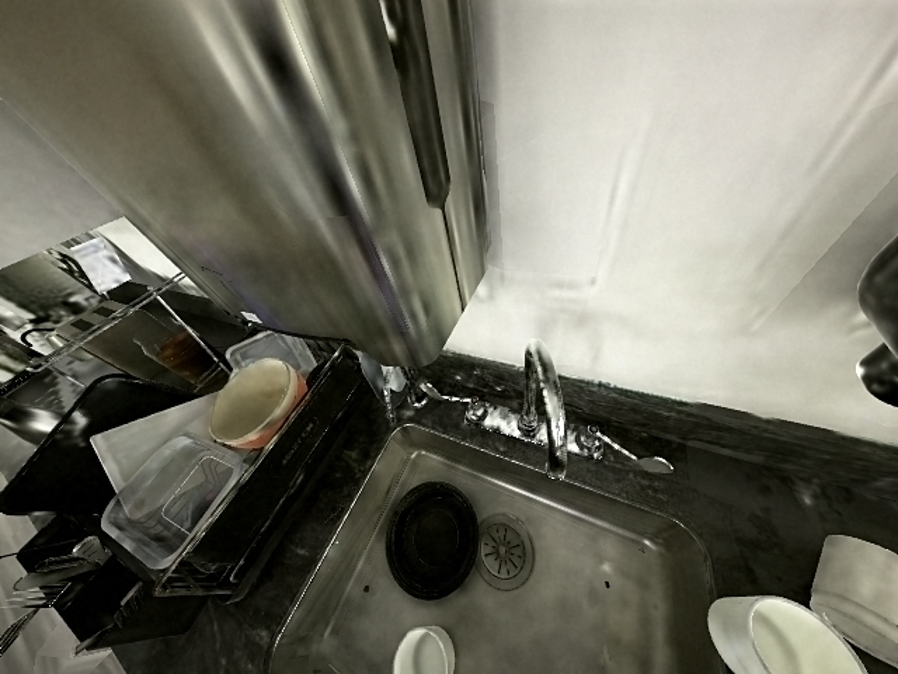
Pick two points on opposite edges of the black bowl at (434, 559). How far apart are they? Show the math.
True span: about 18.3 cm
Opposite edges: (385, 536), (478, 545)
Span in the image = sqrt((478 - 385)^2 + (545 - 536)^2) = 93 px
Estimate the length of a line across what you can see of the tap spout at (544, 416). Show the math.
True span: about 14.6 cm
Opposite edges: (534, 338), (554, 482)
Span in the image = sqrt((554 - 534)^2 + (482 - 338)^2) = 145 px
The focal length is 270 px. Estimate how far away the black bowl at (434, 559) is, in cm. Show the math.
Depth = focal length * true span / span in the image = 270 * 18.3 / 93 = 53.1 cm
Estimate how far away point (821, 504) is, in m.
0.369
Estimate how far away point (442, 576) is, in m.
0.506
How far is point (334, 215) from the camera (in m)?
0.150
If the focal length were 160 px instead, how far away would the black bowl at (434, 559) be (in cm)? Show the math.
Depth = focal length * true span / span in the image = 160 * 18.3 / 93 = 31.5 cm
